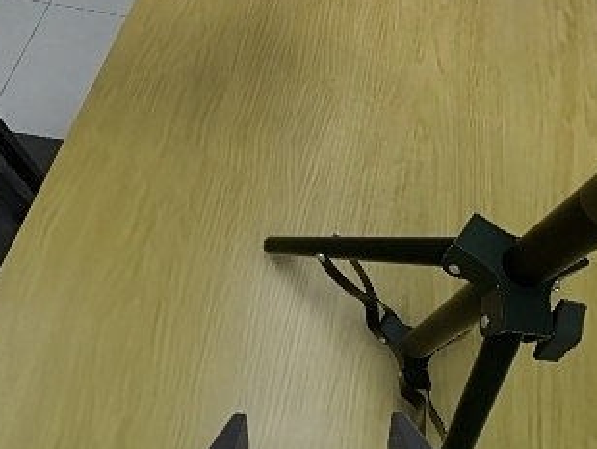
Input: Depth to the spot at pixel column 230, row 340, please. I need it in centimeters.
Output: 34.9 cm
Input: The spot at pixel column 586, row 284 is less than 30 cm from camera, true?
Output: no
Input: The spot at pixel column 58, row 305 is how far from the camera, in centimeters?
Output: 35.4 cm
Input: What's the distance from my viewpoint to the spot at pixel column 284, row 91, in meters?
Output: 0.490 m
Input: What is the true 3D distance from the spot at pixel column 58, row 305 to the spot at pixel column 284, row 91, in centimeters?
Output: 30.8 cm
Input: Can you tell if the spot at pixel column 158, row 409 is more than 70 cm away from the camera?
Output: no
